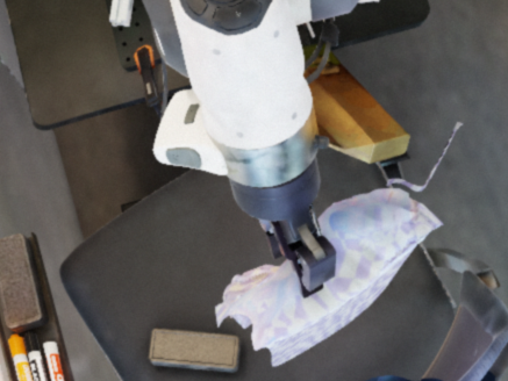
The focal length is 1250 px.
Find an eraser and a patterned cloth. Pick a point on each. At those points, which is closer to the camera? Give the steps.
Eraser: at (20, 309), depth ≈ 167.8 cm
Patterned cloth: at (276, 306), depth ≈ 114.9 cm
Depths: 114.9 < 167.8
Answer: patterned cloth
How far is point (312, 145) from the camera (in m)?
0.996
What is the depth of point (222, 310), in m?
1.239
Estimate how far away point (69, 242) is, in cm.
247.6
